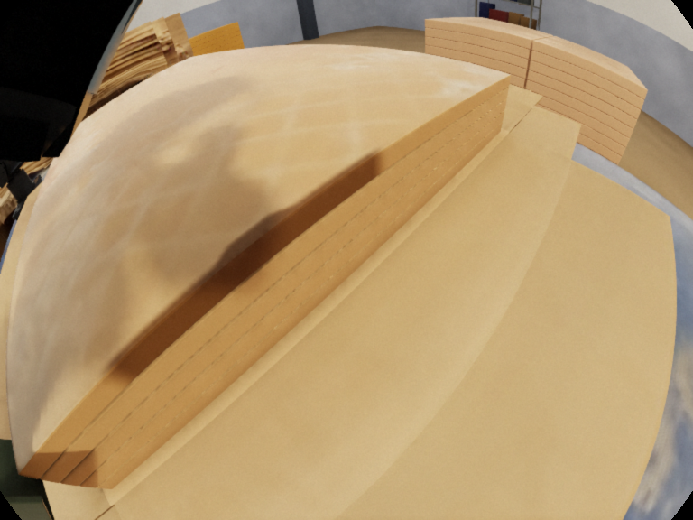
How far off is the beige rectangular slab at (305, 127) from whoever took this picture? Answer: 103 millimetres
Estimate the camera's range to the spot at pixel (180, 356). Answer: 66 millimetres
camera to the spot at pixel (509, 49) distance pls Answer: 983 millimetres
